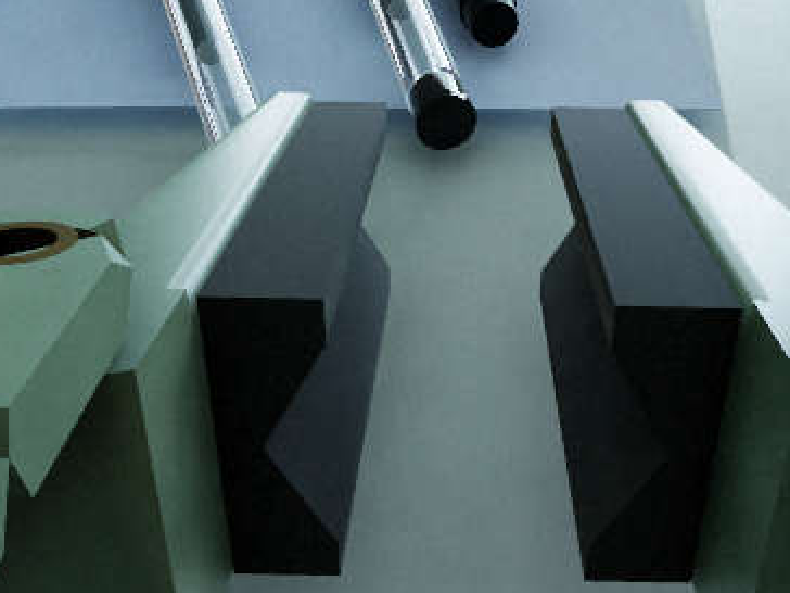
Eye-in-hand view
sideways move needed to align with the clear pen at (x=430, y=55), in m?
left: 0.006 m
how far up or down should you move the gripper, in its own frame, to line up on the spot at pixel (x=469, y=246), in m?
down: 0.016 m
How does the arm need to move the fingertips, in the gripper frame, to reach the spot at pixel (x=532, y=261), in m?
right: 0.009 m; down: 0.017 m; forward: 0.028 m
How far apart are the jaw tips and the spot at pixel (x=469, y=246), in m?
0.035 m
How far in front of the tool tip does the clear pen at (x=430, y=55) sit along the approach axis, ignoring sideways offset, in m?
0.057 m
